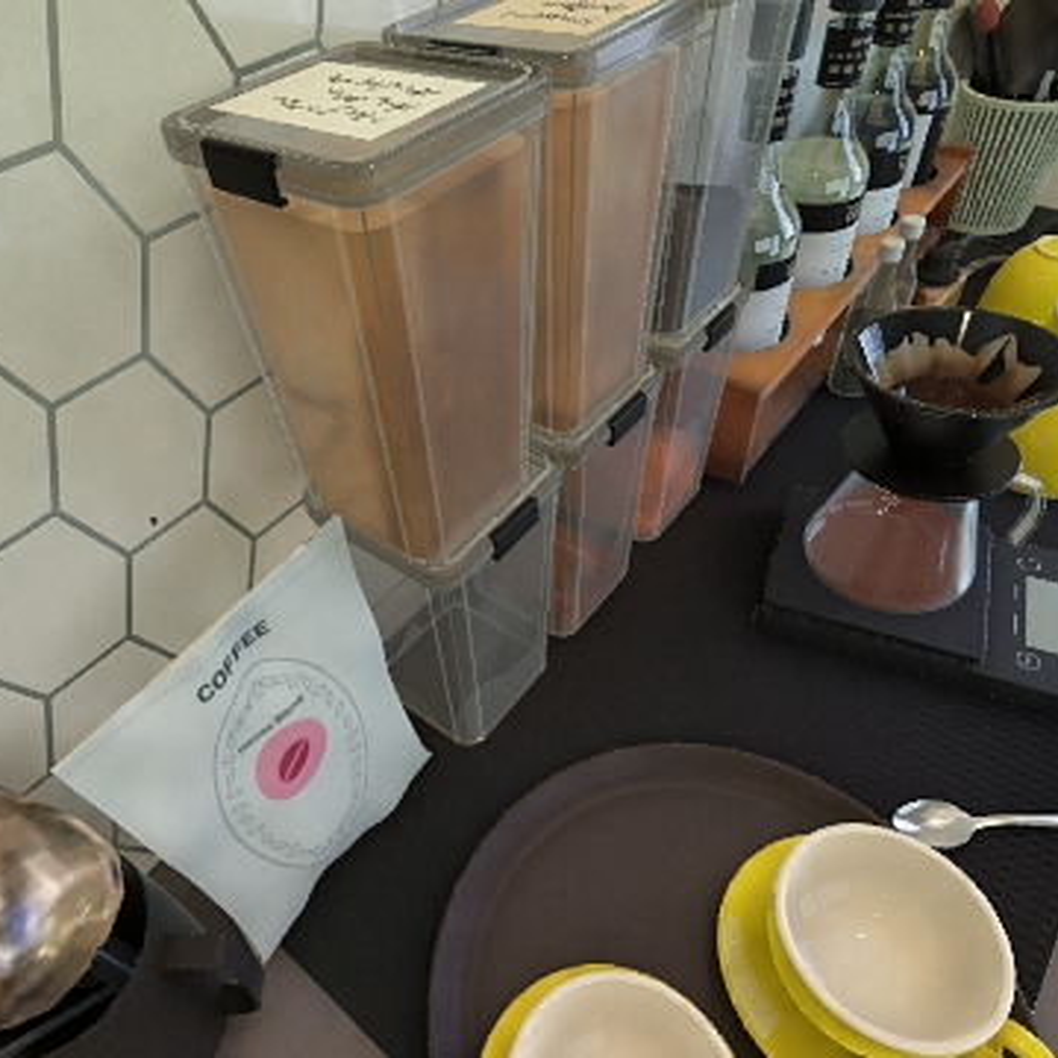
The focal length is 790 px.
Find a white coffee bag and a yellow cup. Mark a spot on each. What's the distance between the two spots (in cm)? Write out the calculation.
White coffee bag: at (245, 721), depth ≈ 36.0 cm
Yellow cup: at (865, 936), depth ≈ 38.8 cm
Difference across the image ≈ 31.9 cm
Depth difference = 38.8 − 36.0 = 2.8 cm
Straight-line distance = √(difference across the image² + depth difference²) = √(31.9² + 2.8²) = 32.0 cm
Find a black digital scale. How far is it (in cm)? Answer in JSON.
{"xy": [1035, 609], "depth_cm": 51.1}
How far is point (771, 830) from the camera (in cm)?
44.3
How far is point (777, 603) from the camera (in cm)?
52.5
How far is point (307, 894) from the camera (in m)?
0.440
